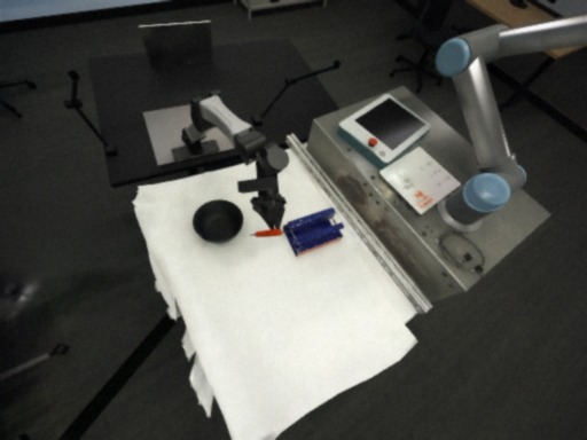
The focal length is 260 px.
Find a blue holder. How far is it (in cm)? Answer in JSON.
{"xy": [325, 233], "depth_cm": 92.3}
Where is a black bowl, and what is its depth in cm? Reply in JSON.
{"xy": [210, 225], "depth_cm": 96.5}
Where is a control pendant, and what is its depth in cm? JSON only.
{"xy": [394, 132], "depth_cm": 98.3}
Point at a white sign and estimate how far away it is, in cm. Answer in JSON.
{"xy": [437, 183], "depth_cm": 91.1}
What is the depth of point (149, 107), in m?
1.286
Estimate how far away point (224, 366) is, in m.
0.756
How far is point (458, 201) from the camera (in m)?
0.821
